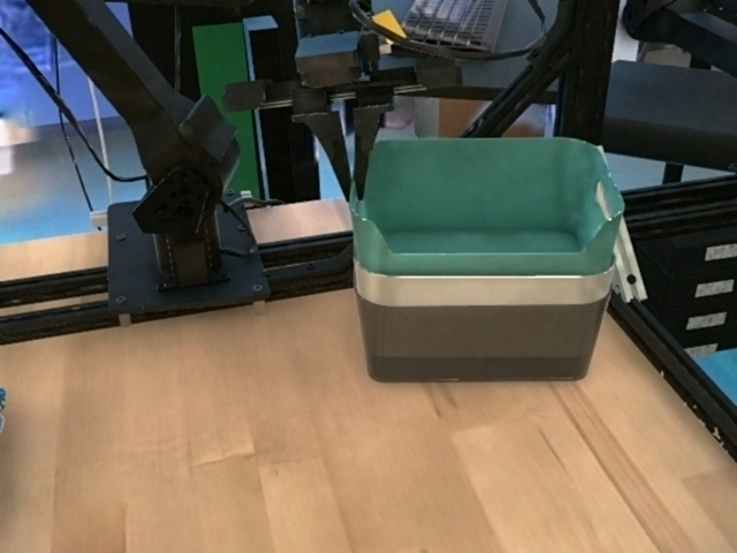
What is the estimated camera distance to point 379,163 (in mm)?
722

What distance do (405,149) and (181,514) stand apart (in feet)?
1.110

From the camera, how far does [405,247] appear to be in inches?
28.67

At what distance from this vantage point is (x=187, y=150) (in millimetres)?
689

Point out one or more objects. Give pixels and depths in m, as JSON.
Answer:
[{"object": "green plastic bin", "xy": [405, 225], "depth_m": 0.746}, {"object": "light grey plastic bin", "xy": [494, 293], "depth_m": 0.629}]

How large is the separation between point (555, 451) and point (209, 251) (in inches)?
13.32

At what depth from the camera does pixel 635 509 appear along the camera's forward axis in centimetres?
57.7

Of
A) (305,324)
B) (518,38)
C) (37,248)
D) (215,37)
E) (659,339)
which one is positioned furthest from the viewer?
(215,37)

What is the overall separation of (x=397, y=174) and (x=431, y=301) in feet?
0.463

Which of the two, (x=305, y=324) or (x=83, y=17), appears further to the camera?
(x=305, y=324)

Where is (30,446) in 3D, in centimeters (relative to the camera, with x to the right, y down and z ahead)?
(-25.1, 12.6, 63.9)

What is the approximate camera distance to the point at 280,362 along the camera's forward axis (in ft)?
2.351

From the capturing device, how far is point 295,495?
59.3 centimetres

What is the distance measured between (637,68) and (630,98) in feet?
0.742

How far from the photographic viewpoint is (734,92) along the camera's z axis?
216.6 centimetres

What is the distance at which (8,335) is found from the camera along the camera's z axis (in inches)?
29.35

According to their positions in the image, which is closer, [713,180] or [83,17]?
[83,17]

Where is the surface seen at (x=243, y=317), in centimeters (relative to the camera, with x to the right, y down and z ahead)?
(-11.2, 3.7, 77.2)
